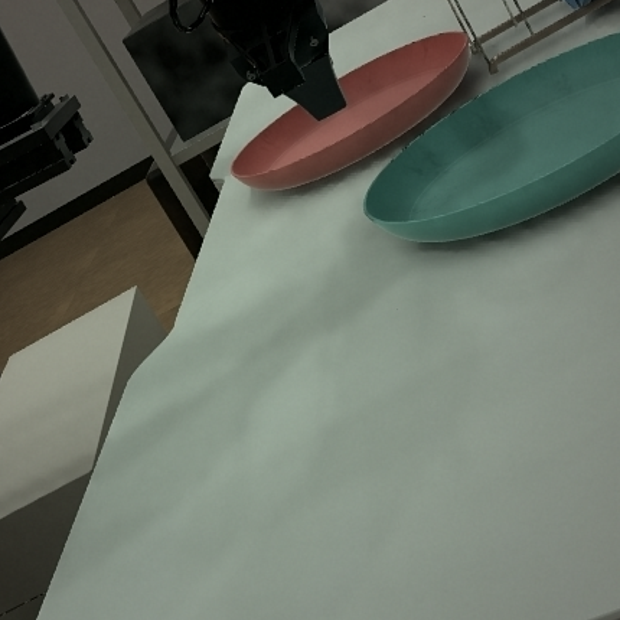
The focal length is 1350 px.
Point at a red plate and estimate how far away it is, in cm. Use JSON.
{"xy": [397, 78], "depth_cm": 107.0}
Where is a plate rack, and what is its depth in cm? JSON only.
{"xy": [534, 41], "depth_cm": 93.7}
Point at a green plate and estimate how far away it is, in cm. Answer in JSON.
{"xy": [570, 144], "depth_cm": 72.4}
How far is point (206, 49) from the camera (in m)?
2.750
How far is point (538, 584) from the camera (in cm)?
41.2
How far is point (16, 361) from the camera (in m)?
1.931
